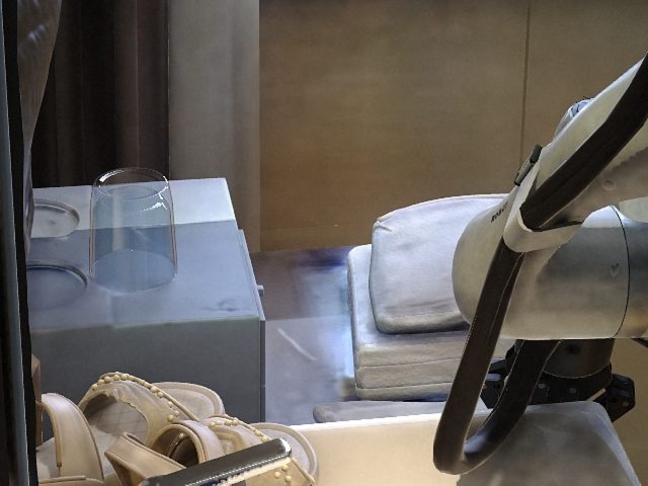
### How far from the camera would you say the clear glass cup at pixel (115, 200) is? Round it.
2.0 m

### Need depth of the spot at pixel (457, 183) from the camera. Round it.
2.6 m

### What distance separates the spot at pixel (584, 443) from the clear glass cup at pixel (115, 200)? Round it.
0.4 m

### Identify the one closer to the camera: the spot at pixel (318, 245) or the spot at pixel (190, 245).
the spot at pixel (190, 245)

